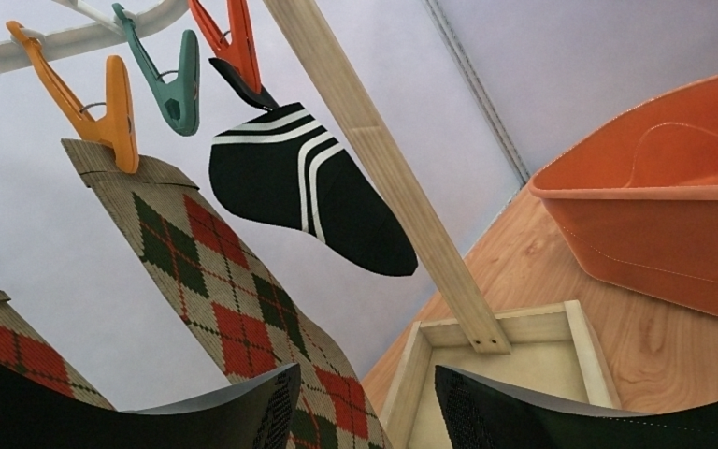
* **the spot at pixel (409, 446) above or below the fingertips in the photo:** below
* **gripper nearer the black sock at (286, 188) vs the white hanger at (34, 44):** the black sock
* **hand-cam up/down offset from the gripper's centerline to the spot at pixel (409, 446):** down 28.7 cm
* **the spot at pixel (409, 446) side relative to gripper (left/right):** right
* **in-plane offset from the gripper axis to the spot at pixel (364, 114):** right 0.3 cm and up 10.9 cm
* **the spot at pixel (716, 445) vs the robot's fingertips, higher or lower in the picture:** lower
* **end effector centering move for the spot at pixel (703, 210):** right 27.5 cm and up 3.1 cm
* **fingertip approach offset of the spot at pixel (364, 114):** 23.1 cm
